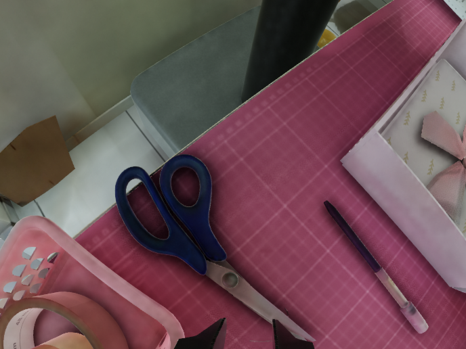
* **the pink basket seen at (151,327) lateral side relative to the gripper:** left
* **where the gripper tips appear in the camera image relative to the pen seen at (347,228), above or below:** below
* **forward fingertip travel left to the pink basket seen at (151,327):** 6.9 centimeters
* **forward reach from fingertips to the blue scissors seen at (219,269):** 8.4 centimeters
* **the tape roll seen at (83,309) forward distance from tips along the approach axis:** 3.8 centimeters
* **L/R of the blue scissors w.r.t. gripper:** left
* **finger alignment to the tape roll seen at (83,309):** left by 11.2 centimeters, then down by 2.4 centimeters
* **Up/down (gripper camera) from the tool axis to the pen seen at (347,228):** up
